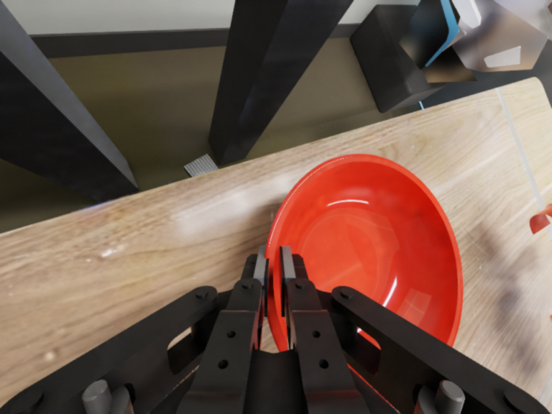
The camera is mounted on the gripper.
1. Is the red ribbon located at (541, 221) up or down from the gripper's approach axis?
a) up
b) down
b
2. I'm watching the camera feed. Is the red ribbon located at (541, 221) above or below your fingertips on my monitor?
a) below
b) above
b
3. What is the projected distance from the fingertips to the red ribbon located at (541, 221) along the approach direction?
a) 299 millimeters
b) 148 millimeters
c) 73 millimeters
b
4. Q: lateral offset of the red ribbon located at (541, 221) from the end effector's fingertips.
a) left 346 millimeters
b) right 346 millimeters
b
